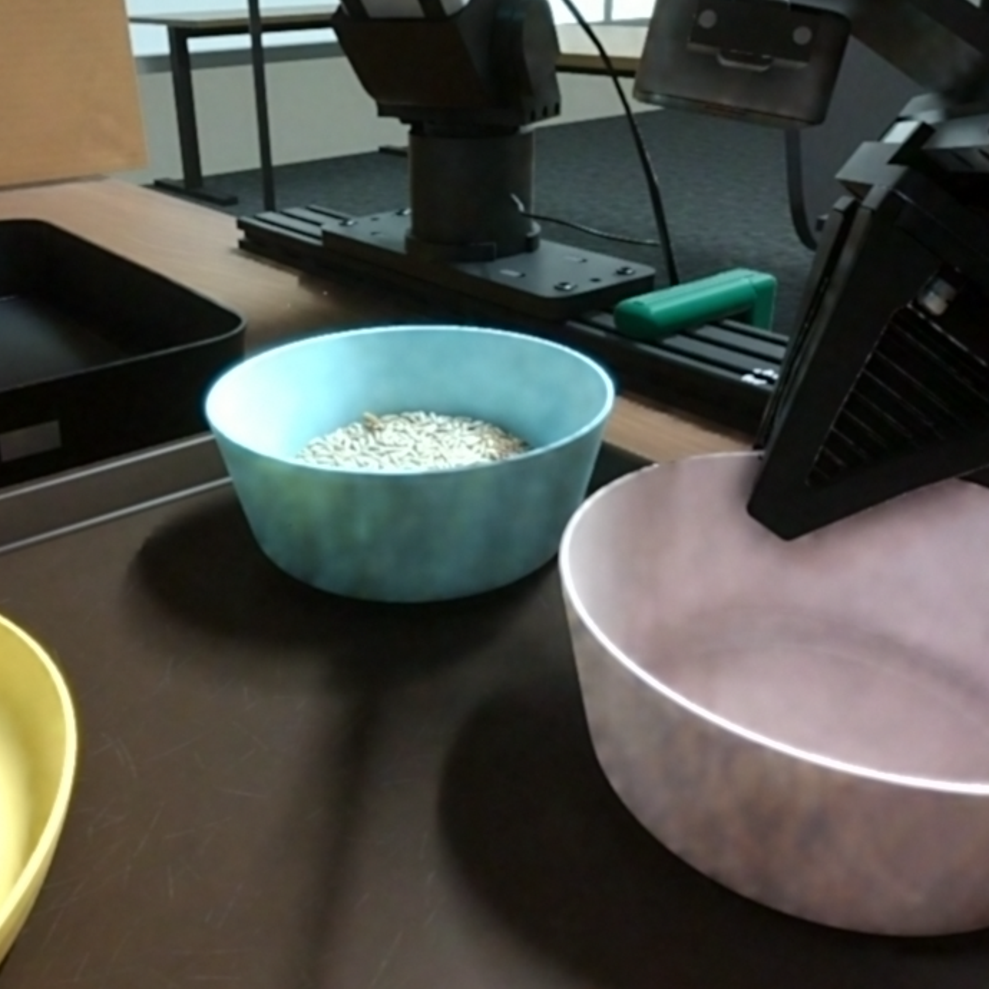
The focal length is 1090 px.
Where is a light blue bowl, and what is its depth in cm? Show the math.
Pixel: (467, 523)
Opposite edges: (225, 464), (593, 464)
Apparent size = 593 - 225 = 368 px
Physical size ≈ 10.0 cm
Depth = focal length * physical size / apparent size = 1090 * 10.0 / 368 = 29.6 cm
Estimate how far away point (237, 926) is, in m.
0.205
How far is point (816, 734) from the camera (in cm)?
24.4
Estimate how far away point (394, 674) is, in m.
0.277
